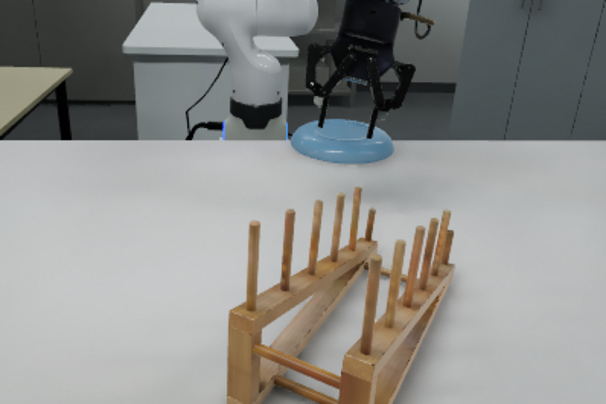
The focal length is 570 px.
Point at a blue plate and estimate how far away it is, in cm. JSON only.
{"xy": [349, 144], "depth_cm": 101.2}
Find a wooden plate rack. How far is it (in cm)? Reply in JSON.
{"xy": [378, 354], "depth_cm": 40.9}
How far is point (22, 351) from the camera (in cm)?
52.6
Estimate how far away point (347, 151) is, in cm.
99.8
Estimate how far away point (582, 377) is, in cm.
53.5
